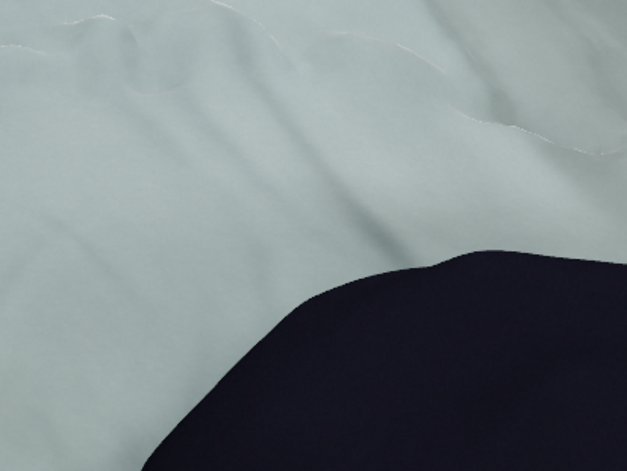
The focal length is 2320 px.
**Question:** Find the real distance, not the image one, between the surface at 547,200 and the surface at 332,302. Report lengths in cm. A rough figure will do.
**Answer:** approx 17 centimeters

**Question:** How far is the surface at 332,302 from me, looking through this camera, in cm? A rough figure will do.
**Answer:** Roughly 54 centimeters from the viewpoint.

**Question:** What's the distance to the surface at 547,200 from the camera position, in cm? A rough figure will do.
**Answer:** Roughly 70 centimeters.

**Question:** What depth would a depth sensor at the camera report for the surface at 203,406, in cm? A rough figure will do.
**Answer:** 52 centimeters, roughly.

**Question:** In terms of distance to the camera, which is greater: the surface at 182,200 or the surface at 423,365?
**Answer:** The more distant is the surface at 182,200.

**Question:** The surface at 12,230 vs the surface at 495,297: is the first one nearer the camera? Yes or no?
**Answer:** No.

